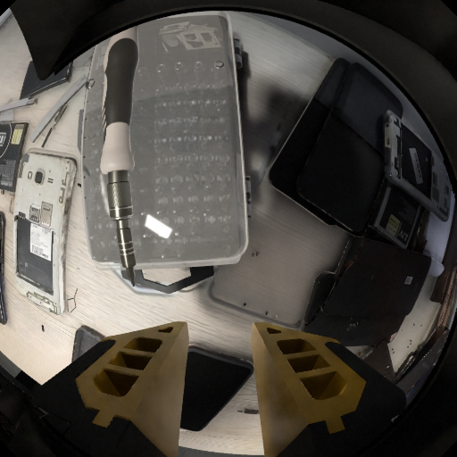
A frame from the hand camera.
Q: Should you shift left or right to be lined up with the white open phone at x=46, y=215?
A: Left, that's it.
Q: What's the vertical misalignment between the gripper heading and the point at x=321, y=170, seen in the wrist cam in m?
A: A correction of 0.066 metres up.
Q: Given the gripper's current pointing direction, how far ahead of the fingertips is the black phone at x=358, y=128 in m?
A: About 0.087 metres.
Q: how far in front of the tool tip is the white open phone at x=46, y=215, along the approach
Use m.
A: 0.068 metres.
